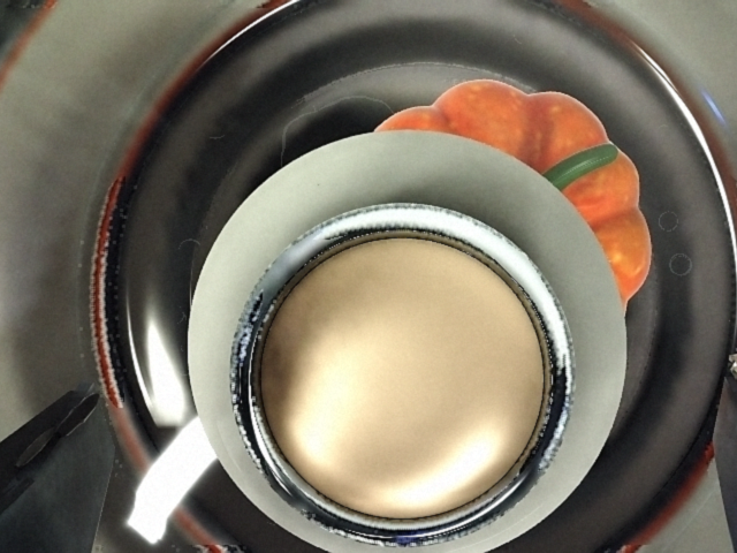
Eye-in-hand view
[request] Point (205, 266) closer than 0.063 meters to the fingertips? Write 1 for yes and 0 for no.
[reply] 1
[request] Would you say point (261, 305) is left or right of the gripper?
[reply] Left.
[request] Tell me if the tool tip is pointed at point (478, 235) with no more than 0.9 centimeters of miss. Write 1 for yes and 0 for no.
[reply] 0
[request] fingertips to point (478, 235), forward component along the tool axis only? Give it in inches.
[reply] Approximately 0.5 inches.
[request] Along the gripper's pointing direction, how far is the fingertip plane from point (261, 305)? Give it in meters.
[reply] Approximately 0.008 meters.
